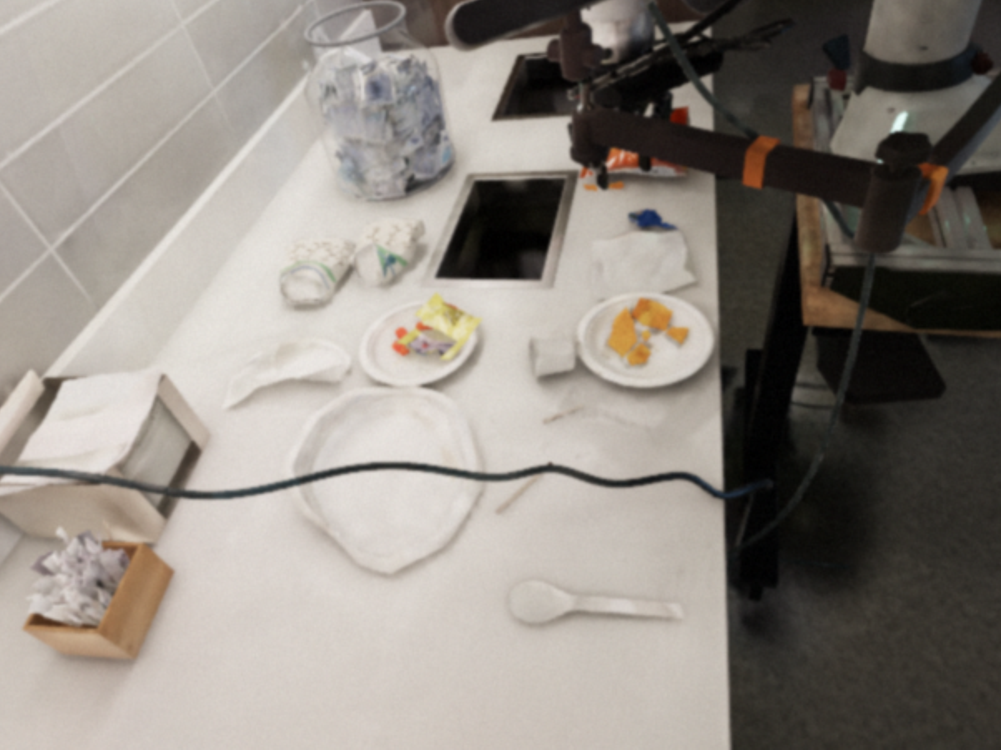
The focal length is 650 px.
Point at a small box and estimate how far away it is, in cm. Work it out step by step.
Position in the image: (95, 606)
Opposite edges: (31, 564), (154, 618)
Size in pixels = √((154 − 31)² + (618 − 564)²) = 134 px
Real size ≈ 12.0 cm
Distance = focal length × real size ÷ size in pixels = 650 × 12.0 ÷ 134 = 58.2 cm
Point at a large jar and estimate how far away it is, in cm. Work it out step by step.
Position in the image: (403, 112)
Opposite edges: (352, 5), (401, 199)
Size in pixels = √((401 − 352)² + (199 − 5)²) = 200 px
Real size ≈ 31.2 cm
Distance = focal length × real size ÷ size in pixels = 650 × 31.2 ÷ 200 = 101.4 cm
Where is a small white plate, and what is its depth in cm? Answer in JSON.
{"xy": [386, 358], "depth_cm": 82.5}
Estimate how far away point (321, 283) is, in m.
0.910
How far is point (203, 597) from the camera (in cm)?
64.0
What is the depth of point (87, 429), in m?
0.684
